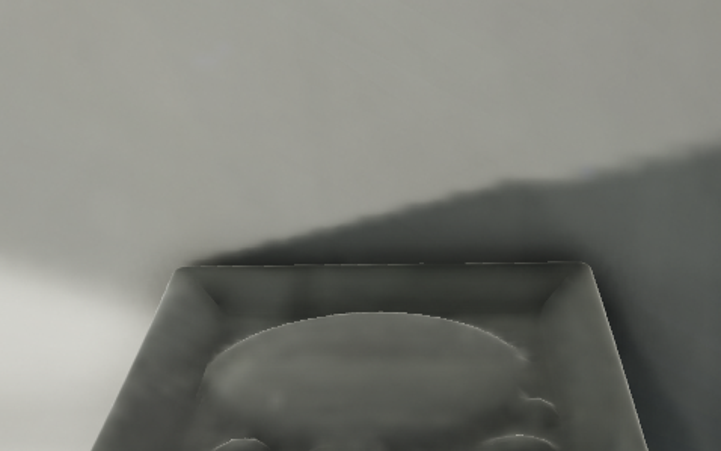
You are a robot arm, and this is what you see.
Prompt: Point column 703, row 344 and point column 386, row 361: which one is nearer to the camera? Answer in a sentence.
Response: Of point column 386, row 361 and point column 703, row 344, the one nearer the lens is point column 386, row 361.

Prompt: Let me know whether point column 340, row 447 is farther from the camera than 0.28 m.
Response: No

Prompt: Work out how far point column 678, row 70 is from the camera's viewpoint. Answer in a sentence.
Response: Point column 678, row 70 lies at roughly 0.16 m from the camera.

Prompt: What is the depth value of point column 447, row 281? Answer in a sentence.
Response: Relative to the camera, point column 447, row 281 sits at a depth of 0.16 m.

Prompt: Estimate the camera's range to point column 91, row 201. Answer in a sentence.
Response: The z-distance from the camera to point column 91, row 201 is 0.16 m.

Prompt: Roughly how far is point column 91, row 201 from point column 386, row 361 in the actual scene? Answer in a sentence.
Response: From point column 91, row 201 to point column 386, row 361 it is 0.05 m.

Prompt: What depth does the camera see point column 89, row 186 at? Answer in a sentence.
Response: The camera's distance to point column 89, row 186 comes out to 0.16 m.

